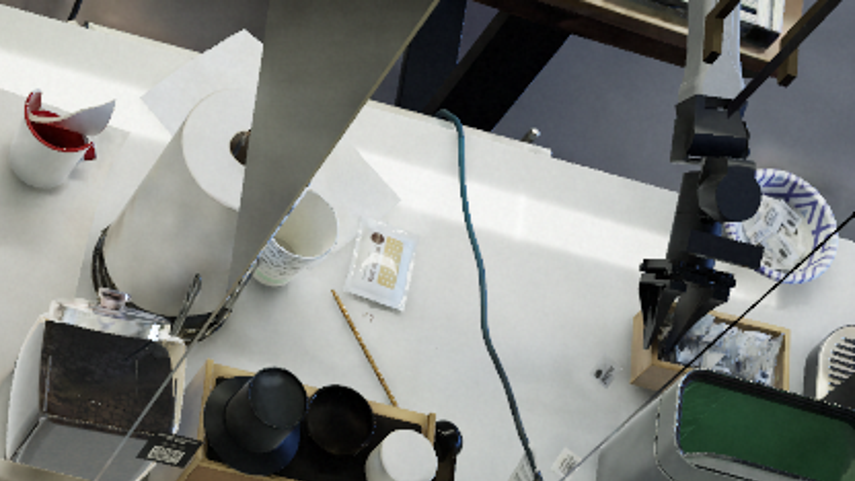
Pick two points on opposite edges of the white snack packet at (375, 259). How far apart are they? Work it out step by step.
True size ≈ 6.9 cm
Opposite edges: (353, 254), (410, 269)
Size in pixels = sqrt((410 - 353)^2 + (269 - 254)^2) = 59 px
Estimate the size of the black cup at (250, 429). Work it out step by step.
True size ≈ 11.6 cm
Opposite edges: (239, 472), (266, 368)
Size in pixels = sqrt((266 - 239)^2 + (472 - 368)^2) = 107 px
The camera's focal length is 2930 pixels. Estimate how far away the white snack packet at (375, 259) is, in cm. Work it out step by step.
Distance = focal length * true size / size in pixels = 2930 * 6.9 / 59 = 342.7 cm
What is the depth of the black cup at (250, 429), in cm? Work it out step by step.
Distance = focal length * true size / size in pixels = 2930 * 11.6 / 107 = 317.6 cm
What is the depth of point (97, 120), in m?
3.199
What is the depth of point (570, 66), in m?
4.651
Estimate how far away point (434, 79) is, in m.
4.434
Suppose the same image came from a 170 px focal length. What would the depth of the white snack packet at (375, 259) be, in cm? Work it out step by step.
Distance = focal length * true size / size in pixels = 170 * 6.9 / 59 = 19.9 cm
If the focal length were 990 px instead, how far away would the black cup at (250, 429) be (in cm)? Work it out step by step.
Distance = focal length * true size / size in pixels = 990 * 11.6 / 107 = 107.3 cm
